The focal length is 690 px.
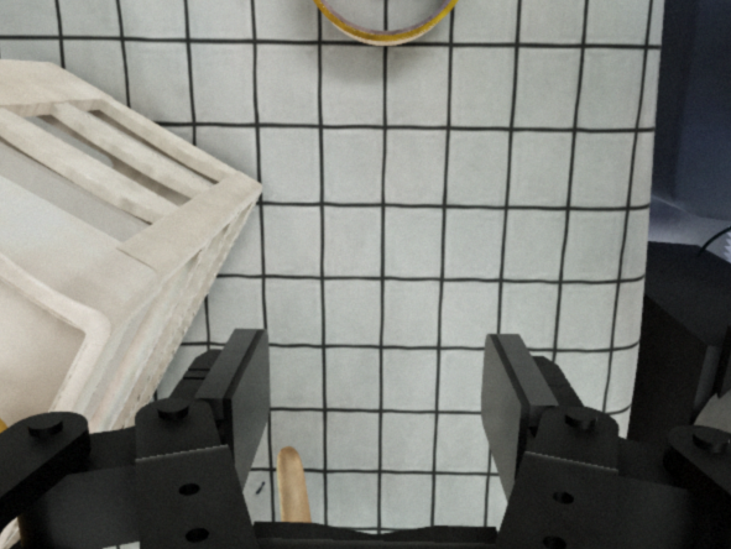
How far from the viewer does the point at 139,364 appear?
33.2cm

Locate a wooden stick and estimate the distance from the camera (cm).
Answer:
[294,506], 32.1 cm

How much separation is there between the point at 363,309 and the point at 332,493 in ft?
0.464

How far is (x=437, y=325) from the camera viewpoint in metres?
0.457

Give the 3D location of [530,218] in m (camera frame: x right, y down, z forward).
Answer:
(0.103, -0.035, 0.436)

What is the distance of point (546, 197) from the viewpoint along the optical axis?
0.432 meters

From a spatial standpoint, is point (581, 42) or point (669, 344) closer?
point (581, 42)

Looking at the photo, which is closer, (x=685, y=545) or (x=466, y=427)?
(x=685, y=545)

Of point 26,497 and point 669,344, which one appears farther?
point 669,344

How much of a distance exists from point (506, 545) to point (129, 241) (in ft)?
0.668

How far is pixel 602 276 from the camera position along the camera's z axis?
44.5 centimetres

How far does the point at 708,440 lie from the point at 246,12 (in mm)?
371

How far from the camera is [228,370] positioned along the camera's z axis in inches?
5.13

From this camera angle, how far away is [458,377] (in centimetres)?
46.7

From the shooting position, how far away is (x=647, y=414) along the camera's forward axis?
54.3 centimetres

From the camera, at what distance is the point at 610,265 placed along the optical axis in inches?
17.45

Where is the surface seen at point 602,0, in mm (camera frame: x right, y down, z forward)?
(136, -157, 400)

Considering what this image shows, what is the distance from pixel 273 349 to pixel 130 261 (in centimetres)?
23.6
